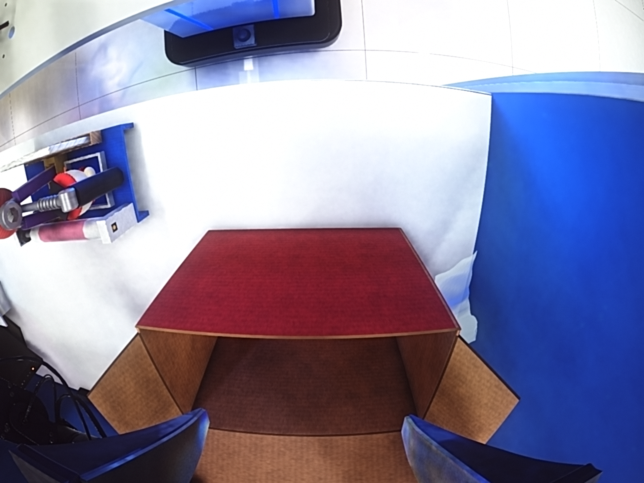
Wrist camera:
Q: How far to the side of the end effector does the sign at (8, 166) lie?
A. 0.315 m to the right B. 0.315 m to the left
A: B
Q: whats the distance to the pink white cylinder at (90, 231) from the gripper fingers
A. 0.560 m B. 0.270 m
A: B
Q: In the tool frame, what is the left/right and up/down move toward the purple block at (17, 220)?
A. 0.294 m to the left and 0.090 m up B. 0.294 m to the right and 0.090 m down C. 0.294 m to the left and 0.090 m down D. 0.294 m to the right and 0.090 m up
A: A
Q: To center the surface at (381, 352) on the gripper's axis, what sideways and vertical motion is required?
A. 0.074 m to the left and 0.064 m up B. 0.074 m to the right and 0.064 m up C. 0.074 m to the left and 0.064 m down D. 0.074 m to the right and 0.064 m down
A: D
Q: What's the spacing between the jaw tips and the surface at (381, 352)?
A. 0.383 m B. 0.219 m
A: B
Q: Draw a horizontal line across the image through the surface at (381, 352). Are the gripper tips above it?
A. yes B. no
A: B
